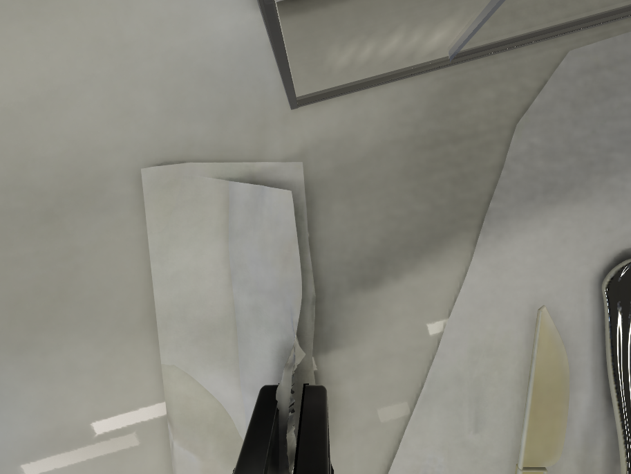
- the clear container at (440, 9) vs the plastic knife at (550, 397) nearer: clear container
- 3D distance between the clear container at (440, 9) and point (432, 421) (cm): 13
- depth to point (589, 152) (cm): 7
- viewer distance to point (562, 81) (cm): 7
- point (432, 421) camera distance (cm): 9
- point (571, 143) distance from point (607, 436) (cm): 12
